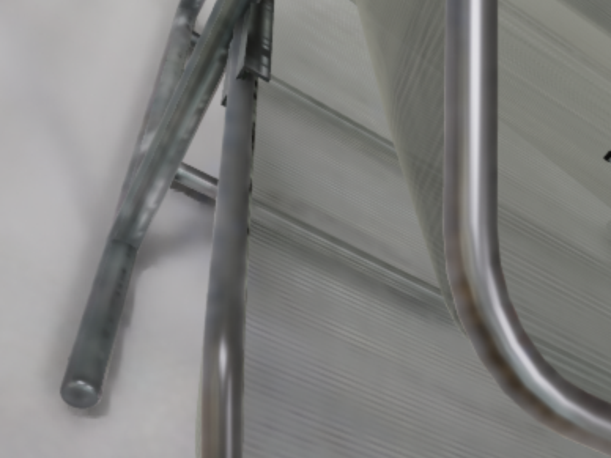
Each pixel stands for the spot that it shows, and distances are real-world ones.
The vector from the spot at pixel 81,101 to the spot at pixel 73,364 has a length of 0.118 meters.
From the viewpoint of this photo, the spot at pixel 73,364 is 0.157 meters away.
The real-world distance between the spot at pixel 183,372 and the spot at pixel 10,73 is approximately 0.118 meters.
Looking through the camera, the spot at pixel 170,391 is about 0.179 meters away.
Along the camera's viewing axis, the spot at pixel 81,101 is 0.248 meters out.
